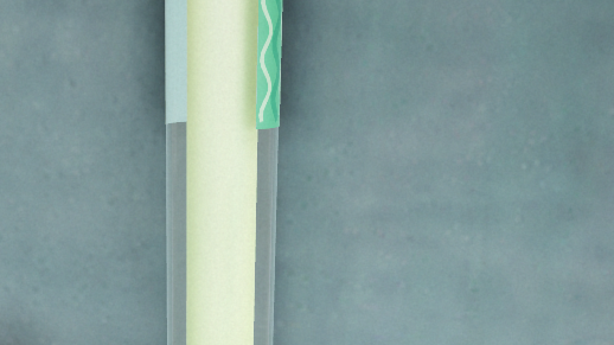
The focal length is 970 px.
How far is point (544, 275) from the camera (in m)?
0.273
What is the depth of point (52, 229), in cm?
27.4
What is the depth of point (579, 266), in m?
0.272
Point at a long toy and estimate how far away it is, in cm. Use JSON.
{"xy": [219, 132], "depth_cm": 23.1}
